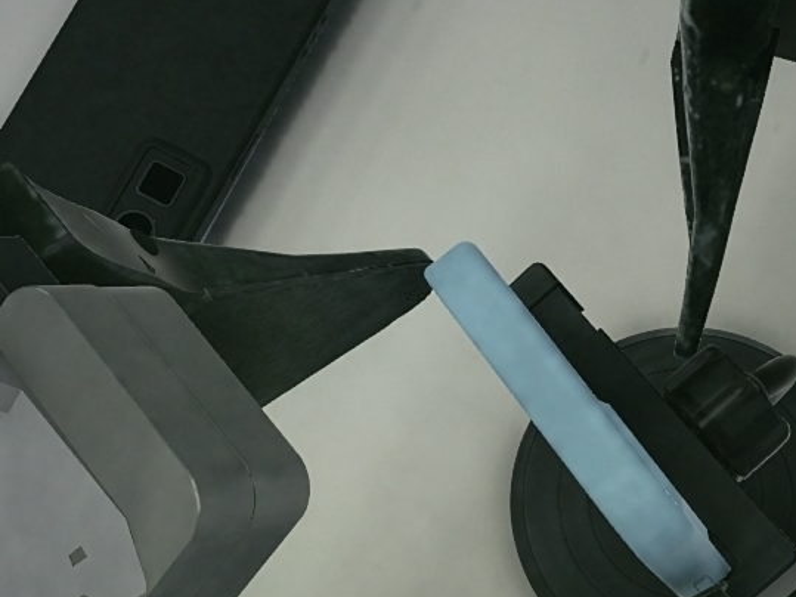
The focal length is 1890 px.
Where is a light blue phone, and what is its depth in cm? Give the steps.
Pixel: (625, 460)
Endpoints: (549, 442), (601, 402)
Apparent size = √((601 − 549)² + (442 − 402)²) = 66 px
Real size ≈ 1.2 cm
Distance from the camera = focal length × real size ÷ apparent size = 1890 × 1.2 ÷ 66 = 34.4 cm
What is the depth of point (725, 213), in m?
0.422
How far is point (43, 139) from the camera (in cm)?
62.0
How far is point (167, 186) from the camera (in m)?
0.613
